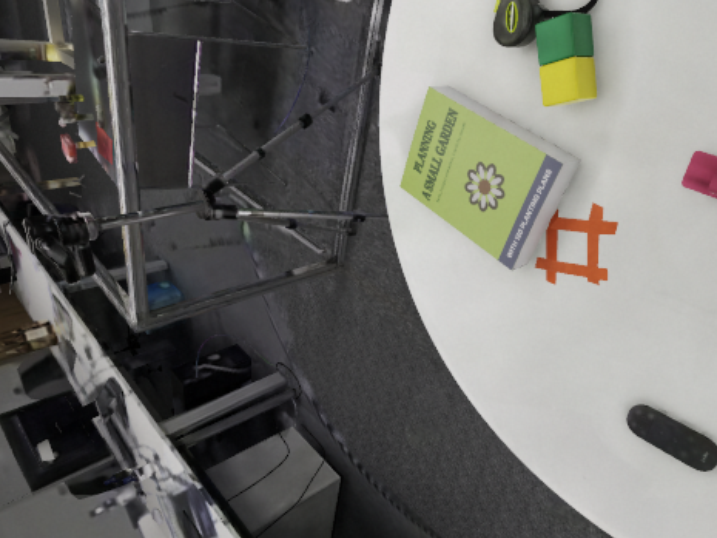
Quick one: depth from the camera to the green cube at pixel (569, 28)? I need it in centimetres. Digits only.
65.8
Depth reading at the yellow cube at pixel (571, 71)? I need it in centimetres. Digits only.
66.8
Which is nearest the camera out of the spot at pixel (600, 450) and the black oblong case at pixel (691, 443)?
black oblong case at pixel (691, 443)
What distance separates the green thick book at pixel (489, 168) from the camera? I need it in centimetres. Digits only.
79.8
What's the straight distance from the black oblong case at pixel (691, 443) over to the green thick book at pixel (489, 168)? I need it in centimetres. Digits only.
45.8
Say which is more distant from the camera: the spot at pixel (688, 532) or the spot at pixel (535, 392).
spot at pixel (535, 392)
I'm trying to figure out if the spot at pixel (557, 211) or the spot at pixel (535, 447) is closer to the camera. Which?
spot at pixel (557, 211)
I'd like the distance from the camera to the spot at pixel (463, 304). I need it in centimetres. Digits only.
95.7
